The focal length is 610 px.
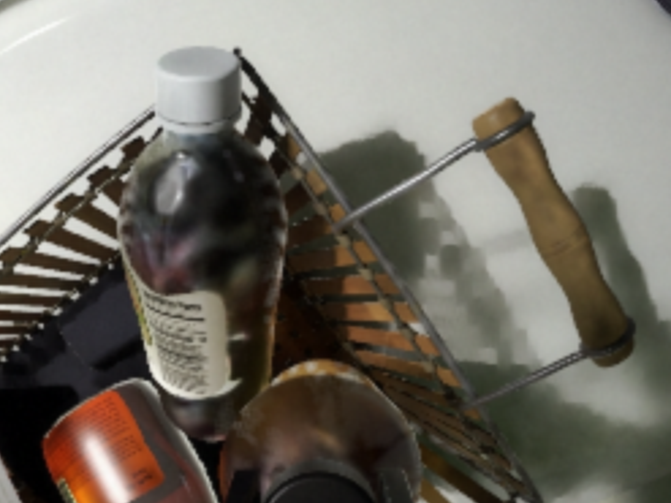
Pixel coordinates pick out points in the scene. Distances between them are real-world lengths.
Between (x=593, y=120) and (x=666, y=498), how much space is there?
27.1cm

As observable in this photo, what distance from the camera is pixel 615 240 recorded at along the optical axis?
337mm

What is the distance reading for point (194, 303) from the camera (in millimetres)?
219

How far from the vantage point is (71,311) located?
0.31 meters

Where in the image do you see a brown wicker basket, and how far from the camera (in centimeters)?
(547,227), 19.8 centimeters

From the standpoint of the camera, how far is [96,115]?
312 mm

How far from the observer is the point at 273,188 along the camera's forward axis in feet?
0.73

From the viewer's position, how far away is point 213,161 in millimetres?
204

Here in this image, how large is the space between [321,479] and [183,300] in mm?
104

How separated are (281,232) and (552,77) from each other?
18.7 centimetres

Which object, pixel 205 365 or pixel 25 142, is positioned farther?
pixel 25 142

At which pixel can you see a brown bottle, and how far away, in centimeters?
(199, 259), 20.8 centimeters

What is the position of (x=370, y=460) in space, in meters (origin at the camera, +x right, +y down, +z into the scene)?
(0.011, 0.061, 0.169)

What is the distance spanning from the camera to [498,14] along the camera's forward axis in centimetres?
30.6

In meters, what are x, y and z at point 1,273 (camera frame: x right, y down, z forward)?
(-0.149, 0.008, 0.242)

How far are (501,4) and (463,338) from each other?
0.19 meters

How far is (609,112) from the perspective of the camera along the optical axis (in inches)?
12.58
